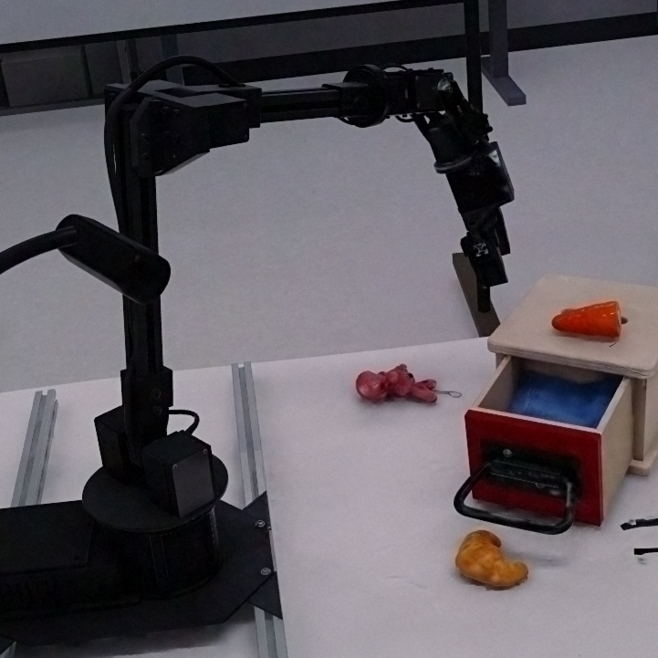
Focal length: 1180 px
the pink rabbit located at (373, 385)-the wooden drawer box located at (590, 465) closer to camera	The wooden drawer box.
the point at (238, 134) z distance from camera	805 millimeters.
point-to-point distance the wooden drawer box located at (590, 465)–the pink rabbit located at (373, 385)	284 millimeters.
